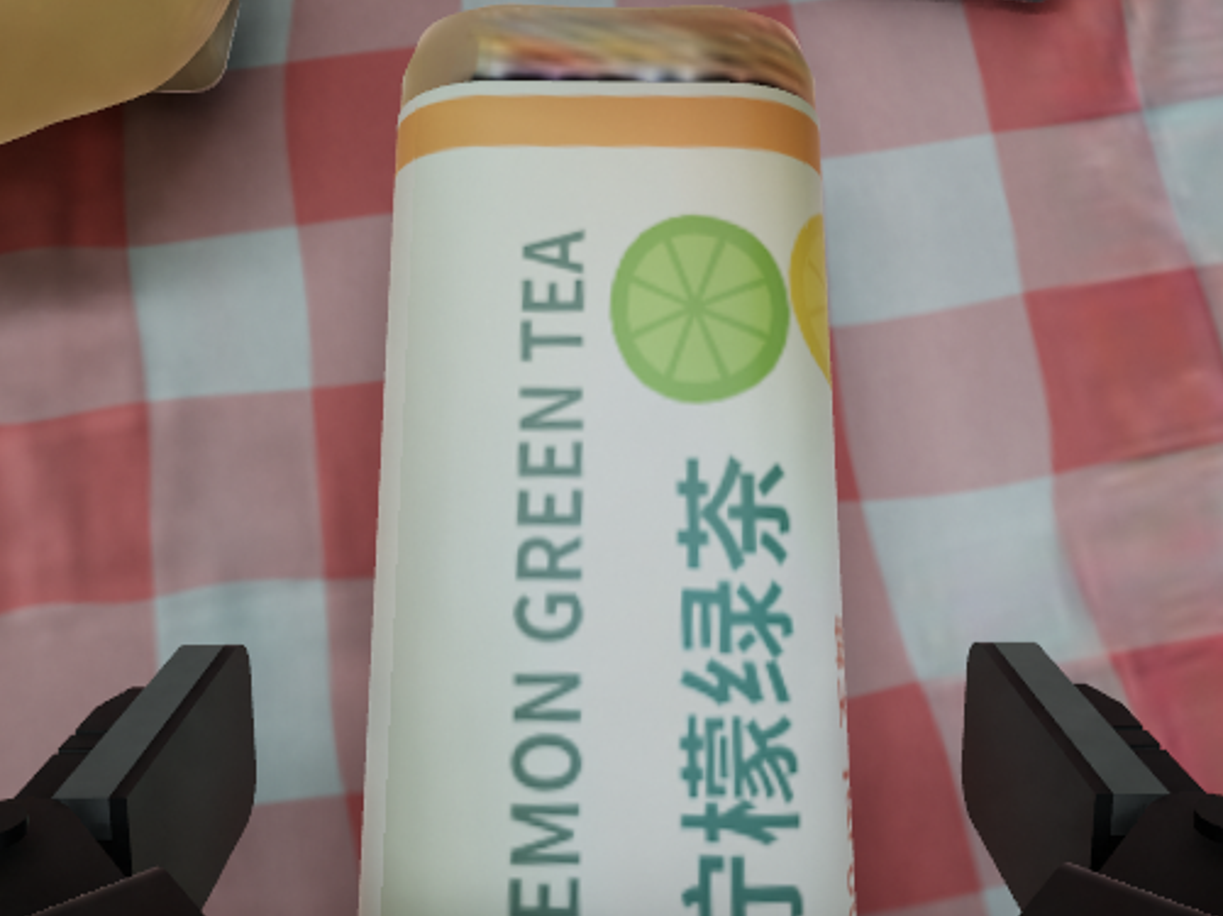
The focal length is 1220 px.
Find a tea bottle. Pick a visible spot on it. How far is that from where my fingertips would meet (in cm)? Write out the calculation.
Where the fingertips would meet: pixel (608, 696), depth ~ 15.1 cm
Tea bottle: pixel (682, 445), depth ~ 14.5 cm
Forward = object depth - fingertip depth = 14.5 - 15.1 = -0.6 cm
Right of the fingertips ~ 0.9 cm
Down from the fingertips ~ -3.1 cm
Straight-line distance = sqrt(forward**2 + right**2 + down**2) = sqrt((-0.6)**2 + 0.9**2 + (-3.1)**2) = 3.3 cm
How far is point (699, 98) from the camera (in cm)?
15.7
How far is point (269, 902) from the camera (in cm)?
18.7
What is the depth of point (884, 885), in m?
0.188
